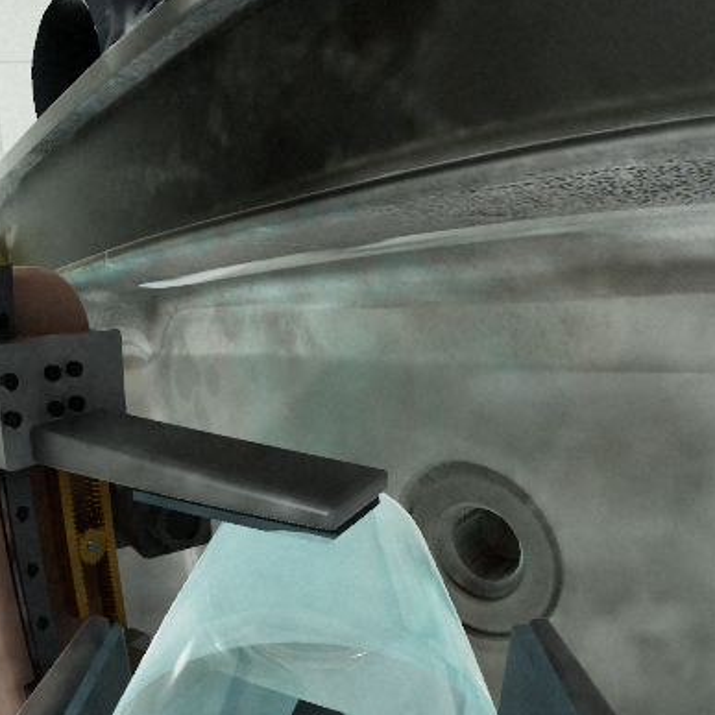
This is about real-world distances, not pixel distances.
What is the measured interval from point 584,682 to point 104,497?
12.5 centimetres

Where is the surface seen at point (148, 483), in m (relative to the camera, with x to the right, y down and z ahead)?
(-0.038, 0.022, 0.109)

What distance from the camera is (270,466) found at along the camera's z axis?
111 mm

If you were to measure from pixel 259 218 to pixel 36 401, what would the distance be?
0.106 m

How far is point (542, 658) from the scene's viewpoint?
0.286 ft

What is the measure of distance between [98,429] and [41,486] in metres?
0.034

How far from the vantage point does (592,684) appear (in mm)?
79

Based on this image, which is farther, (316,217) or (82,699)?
(316,217)

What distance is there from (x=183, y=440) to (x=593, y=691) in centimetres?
8.7

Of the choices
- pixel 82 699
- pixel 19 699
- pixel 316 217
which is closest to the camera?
pixel 82 699

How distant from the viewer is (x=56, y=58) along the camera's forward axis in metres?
1.052

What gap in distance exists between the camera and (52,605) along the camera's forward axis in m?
0.144

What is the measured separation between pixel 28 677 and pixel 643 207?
221 millimetres

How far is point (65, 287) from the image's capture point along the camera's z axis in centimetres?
14.8

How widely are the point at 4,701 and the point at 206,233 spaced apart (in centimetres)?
17.2

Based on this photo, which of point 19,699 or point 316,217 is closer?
point 19,699

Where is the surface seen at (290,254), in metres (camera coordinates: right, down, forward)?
(-0.031, -0.048, 0.293)

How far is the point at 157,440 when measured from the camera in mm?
121

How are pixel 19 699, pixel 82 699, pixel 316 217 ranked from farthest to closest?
1. pixel 316 217
2. pixel 19 699
3. pixel 82 699

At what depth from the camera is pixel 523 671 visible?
0.089 meters

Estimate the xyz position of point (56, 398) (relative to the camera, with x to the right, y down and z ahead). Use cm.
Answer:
(-6.7, 0.8, 13.0)

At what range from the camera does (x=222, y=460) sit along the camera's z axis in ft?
0.366
